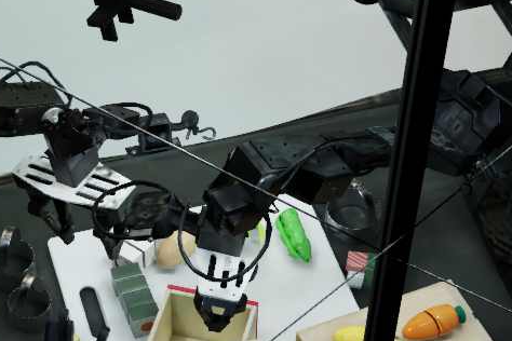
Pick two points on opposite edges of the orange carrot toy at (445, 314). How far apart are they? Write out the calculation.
Actual size: about 3.1 cm
Edges: (440, 305), (453, 328)
Size in the image = sqrt((453 - 440)^2 + (328 - 305)^2) = 26 px
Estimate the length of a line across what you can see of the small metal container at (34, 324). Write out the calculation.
Actual size: about 5.4 cm
Edges: (8, 306), (50, 300)
Size in the image = sqrt((50 - 8)^2 + (306 - 300)^2) = 42 px
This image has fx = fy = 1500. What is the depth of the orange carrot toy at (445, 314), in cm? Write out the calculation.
Depth = focal length * actual size / size in the image = 1500 * 3.1 / 26 = 178.8 cm
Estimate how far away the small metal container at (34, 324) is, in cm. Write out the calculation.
Depth = focal length * actual size / size in the image = 1500 * 5.4 / 42 = 192.9 cm
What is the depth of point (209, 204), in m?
1.506
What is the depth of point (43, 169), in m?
1.729
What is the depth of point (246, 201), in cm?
149.9
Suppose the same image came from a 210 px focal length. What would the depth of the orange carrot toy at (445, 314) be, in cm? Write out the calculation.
Depth = focal length * actual size / size in the image = 210 * 3.1 / 26 = 25.0 cm
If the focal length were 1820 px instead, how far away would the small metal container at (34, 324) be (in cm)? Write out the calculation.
Depth = focal length * actual size / size in the image = 1820 * 5.4 / 42 = 234.0 cm
